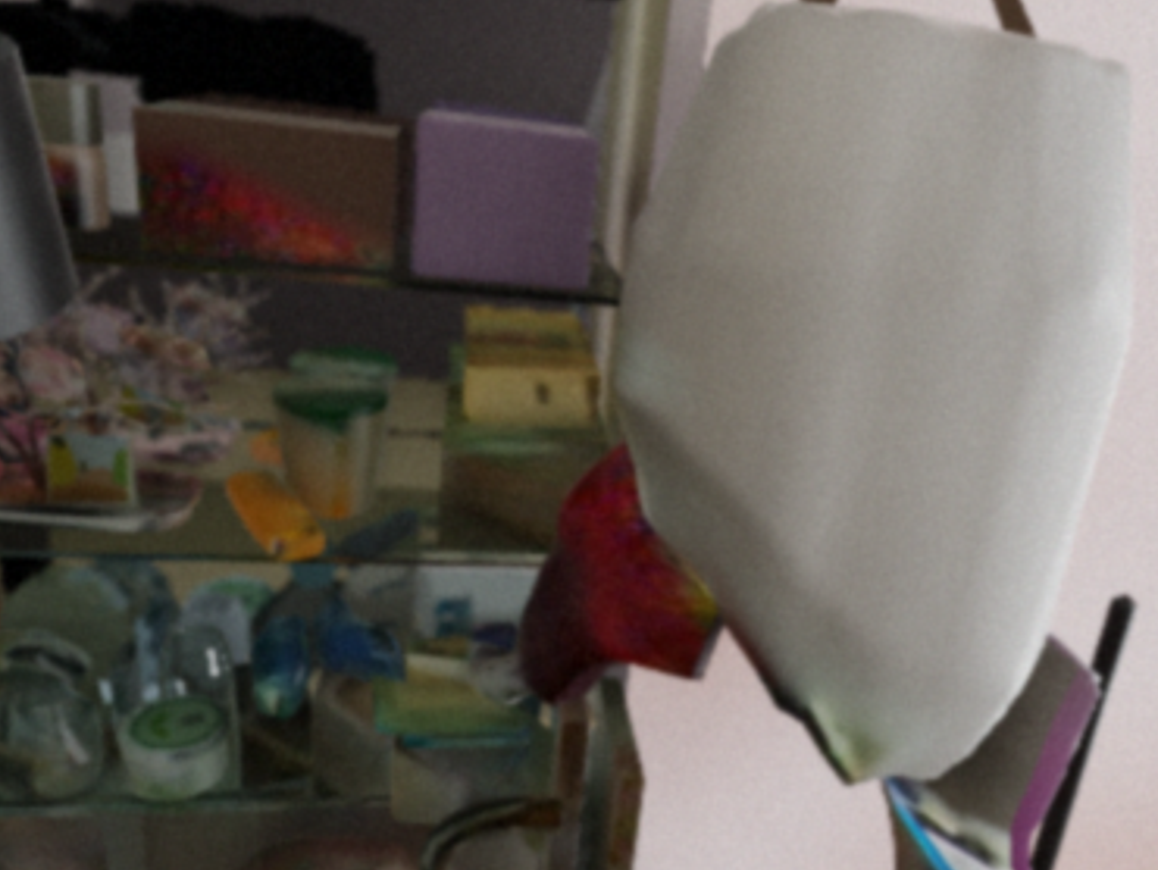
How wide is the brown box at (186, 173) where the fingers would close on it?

11.9 centimeters

